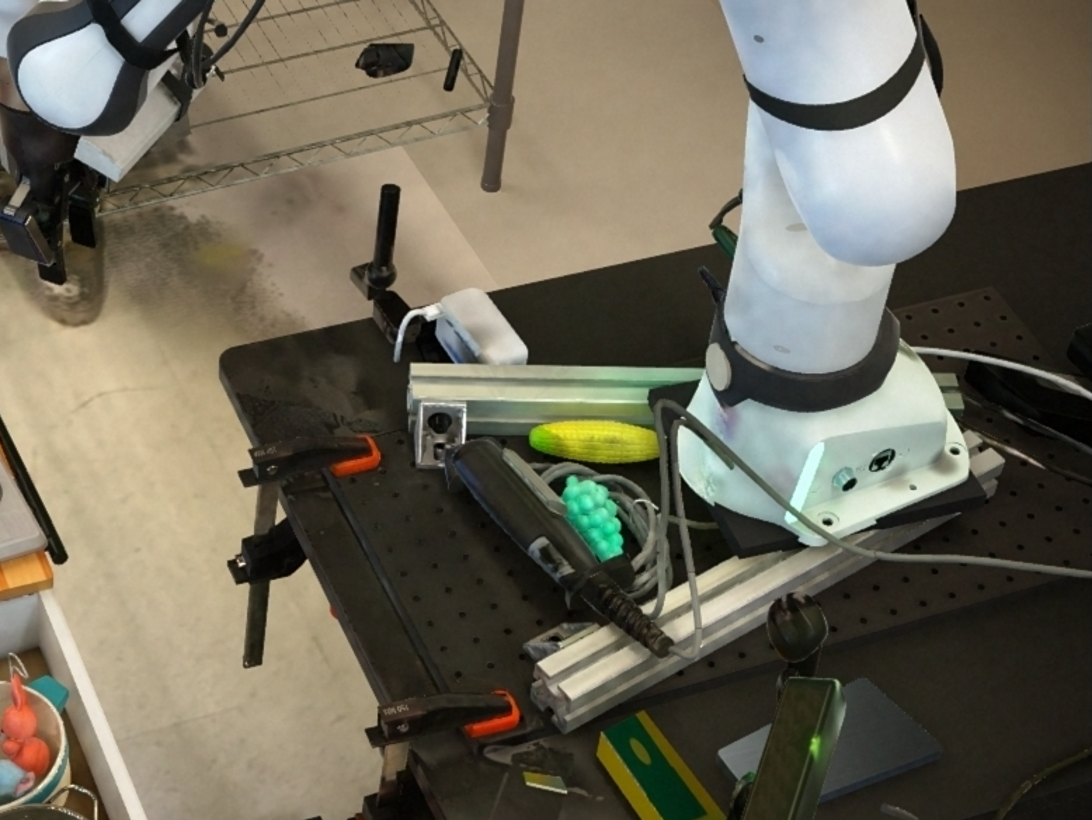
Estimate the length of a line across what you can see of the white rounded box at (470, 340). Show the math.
True size: about 5.3 cm
Edges: (450, 356), (503, 316)
Size in pixels = sqrt((503 - 450)^2 + (356 - 316)^2) = 66 px
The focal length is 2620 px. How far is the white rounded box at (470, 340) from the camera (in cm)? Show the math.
Depth = focal length * true size / size in pixels = 2620 * 5.3 / 66 = 210.4 cm
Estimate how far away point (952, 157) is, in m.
1.67
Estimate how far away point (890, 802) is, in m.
1.83
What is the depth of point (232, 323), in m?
3.19
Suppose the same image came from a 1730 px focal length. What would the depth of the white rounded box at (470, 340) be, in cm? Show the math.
Depth = focal length * true size / size in pixels = 1730 * 5.3 / 66 = 138.9 cm
